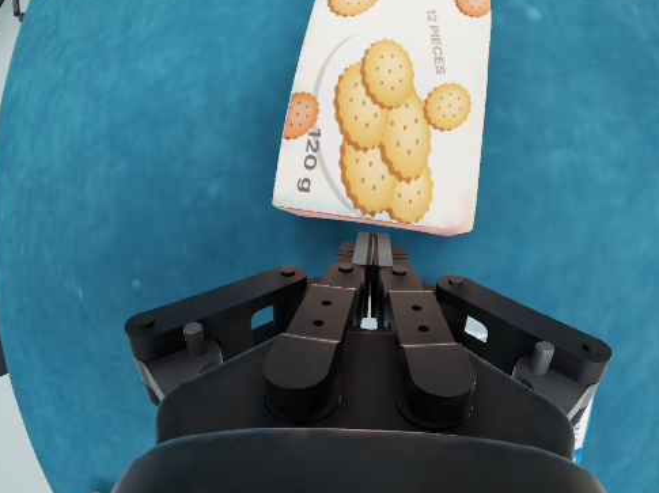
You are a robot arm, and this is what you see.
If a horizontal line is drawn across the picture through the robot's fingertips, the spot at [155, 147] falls above it.
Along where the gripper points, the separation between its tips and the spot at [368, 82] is 2cm.
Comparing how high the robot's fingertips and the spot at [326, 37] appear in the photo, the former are lower.
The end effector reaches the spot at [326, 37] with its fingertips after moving 2cm left, 10cm up and 2cm forward.
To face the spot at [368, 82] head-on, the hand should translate 0cm left and 8cm up.
